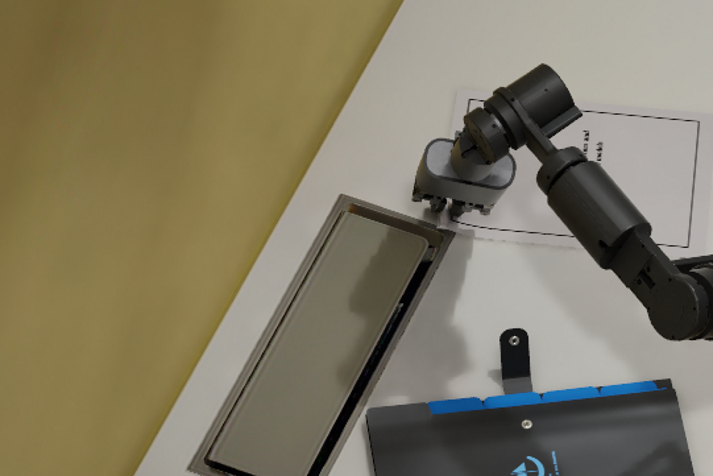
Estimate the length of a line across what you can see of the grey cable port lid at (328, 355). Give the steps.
Real size ≈ 10.6 cm
Endpoints: (279, 328), (361, 373)
Size in pixels = sqrt((361 - 279)^2 + (373 - 328)^2) = 94 px
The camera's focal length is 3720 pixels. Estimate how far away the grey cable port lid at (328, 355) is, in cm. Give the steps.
Distance from the camera = focal length * real size / size in pixels = 3720 * 10.6 / 94 = 419.5 cm
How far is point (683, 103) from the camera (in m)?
4.253
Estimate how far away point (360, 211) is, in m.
4.142
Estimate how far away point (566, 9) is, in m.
4.329
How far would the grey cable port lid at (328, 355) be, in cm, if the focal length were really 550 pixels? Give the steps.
Distance from the camera = focal length * real size / size in pixels = 550 * 10.6 / 94 = 62.0 cm
